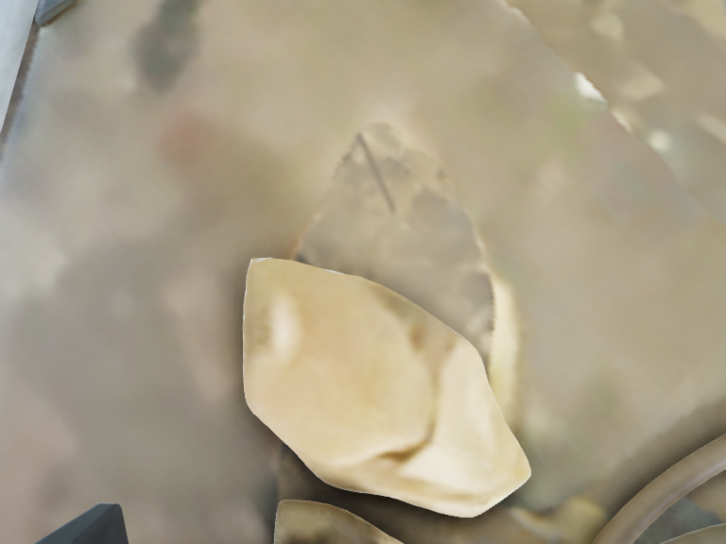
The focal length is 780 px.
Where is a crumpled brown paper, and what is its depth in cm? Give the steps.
Location: (406, 433)
Endpoints: (243, 356), (504, 420)
Apparent size = sqrt((504 - 243)^2 + (420 - 356)^2) = 269 px
Real size ≈ 6.1 cm
Depth = focal length * real size / apparent size = 780 * 6.1 / 269 = 17.7 cm
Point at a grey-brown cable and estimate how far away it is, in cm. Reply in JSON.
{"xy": [627, 530], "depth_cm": 17.3}
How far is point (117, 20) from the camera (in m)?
0.237
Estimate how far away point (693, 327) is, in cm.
19.4
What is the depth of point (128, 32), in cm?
23.5
